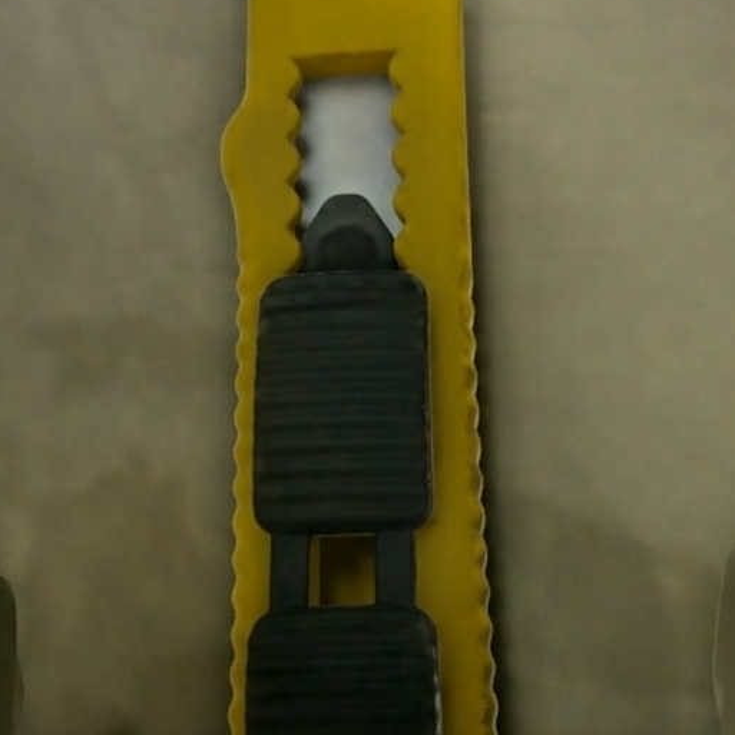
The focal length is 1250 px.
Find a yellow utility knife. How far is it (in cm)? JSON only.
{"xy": [374, 639], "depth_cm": 9.4}
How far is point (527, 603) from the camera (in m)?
0.107
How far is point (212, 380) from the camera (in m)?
0.114
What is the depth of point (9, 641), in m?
0.086
